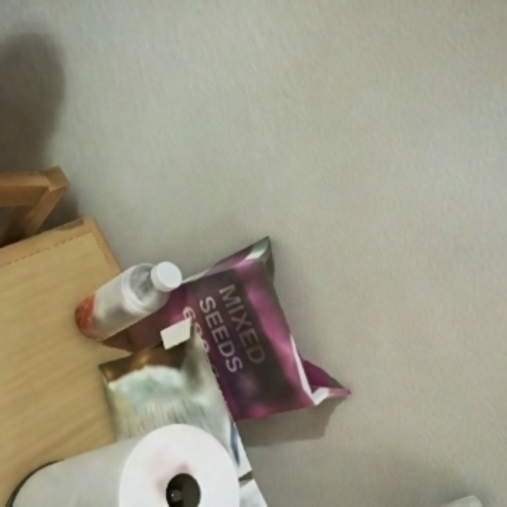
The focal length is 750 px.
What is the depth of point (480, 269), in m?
0.78
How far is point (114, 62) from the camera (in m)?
1.01
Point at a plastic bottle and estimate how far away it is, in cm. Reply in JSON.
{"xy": [97, 311], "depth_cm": 102.0}
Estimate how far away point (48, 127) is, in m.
1.15
